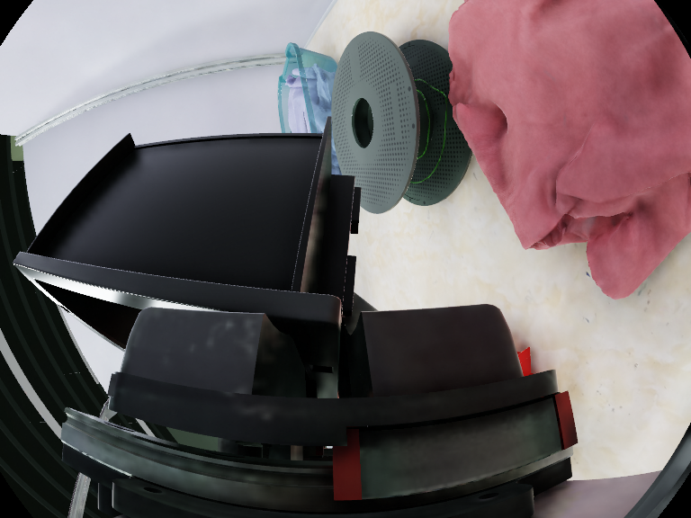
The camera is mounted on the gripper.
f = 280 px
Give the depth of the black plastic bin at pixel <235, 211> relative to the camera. Estimated at 7.2 centimetres.
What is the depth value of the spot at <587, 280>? Approximately 14.3 centimetres.
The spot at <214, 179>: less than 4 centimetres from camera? No
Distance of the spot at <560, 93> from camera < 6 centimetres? No
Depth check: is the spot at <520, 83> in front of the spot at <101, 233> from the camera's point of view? No
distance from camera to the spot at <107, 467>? Roughly 2.1 centimetres.
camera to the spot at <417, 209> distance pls That's 33.7 centimetres.
